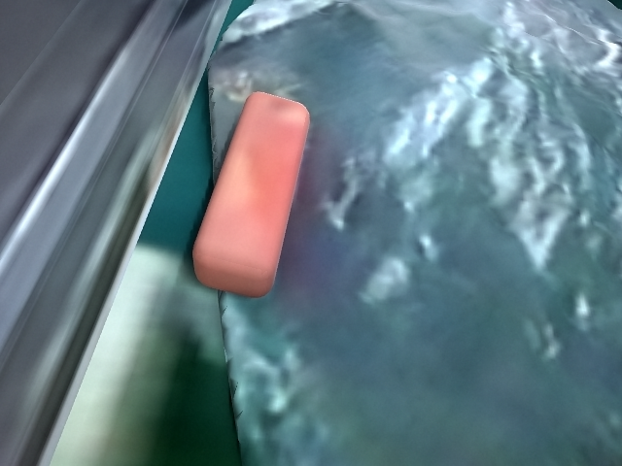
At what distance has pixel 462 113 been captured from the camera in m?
0.262

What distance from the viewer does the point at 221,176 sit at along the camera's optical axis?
0.686 ft

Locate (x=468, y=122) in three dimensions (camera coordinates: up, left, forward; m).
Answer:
(0.059, -0.085, 0.259)

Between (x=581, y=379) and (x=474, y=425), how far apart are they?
0.050 metres

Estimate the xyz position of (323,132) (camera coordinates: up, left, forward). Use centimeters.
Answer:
(5.2, -0.6, 25.1)

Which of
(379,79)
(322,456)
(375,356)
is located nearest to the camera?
(322,456)

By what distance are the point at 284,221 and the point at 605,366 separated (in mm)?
142

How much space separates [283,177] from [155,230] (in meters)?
0.068

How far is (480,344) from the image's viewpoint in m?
0.194

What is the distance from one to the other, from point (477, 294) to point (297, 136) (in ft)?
0.358

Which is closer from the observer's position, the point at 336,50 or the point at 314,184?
the point at 314,184

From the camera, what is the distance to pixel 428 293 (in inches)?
8.20

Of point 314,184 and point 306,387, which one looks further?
point 314,184

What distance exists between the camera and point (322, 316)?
19.8 cm

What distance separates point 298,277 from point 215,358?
0.048 metres

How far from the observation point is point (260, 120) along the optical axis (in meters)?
0.229

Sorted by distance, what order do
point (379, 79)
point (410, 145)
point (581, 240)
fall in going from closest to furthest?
point (581, 240), point (410, 145), point (379, 79)

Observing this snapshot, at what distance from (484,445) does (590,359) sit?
59mm

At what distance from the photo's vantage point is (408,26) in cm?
31.1

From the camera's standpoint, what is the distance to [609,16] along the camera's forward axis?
364mm

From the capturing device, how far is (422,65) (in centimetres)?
28.2

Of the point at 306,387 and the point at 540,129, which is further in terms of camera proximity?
the point at 540,129

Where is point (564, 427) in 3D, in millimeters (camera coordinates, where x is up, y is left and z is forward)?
(-73, -95, 181)
